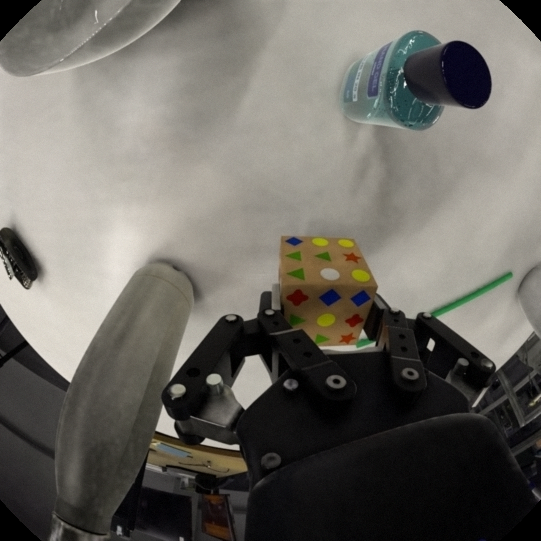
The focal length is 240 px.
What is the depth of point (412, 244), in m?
0.21
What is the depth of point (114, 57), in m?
0.11
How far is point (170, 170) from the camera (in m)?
0.17
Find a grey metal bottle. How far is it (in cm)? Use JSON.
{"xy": [134, 343], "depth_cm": 14.1}
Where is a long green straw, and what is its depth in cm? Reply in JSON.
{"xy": [440, 312], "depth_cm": 25.1}
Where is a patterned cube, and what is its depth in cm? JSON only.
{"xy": [315, 294], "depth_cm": 12.8}
